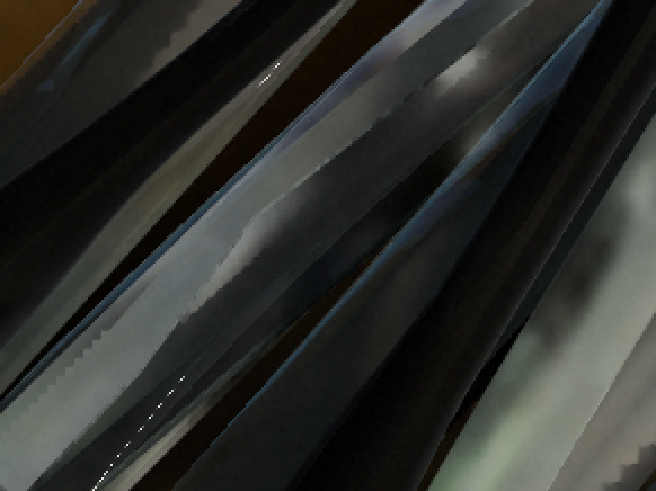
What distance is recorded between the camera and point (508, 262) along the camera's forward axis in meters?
0.217

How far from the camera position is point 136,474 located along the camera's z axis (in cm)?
25.5

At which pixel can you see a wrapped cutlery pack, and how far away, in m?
(267, 230), 0.249 m

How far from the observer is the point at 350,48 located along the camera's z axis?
33.2 cm

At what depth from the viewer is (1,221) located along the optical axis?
0.240 meters

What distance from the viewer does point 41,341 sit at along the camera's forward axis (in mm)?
263

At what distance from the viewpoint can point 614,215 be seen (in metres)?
0.228

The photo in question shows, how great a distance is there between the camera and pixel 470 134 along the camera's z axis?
0.262 metres

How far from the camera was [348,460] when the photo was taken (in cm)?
21.9
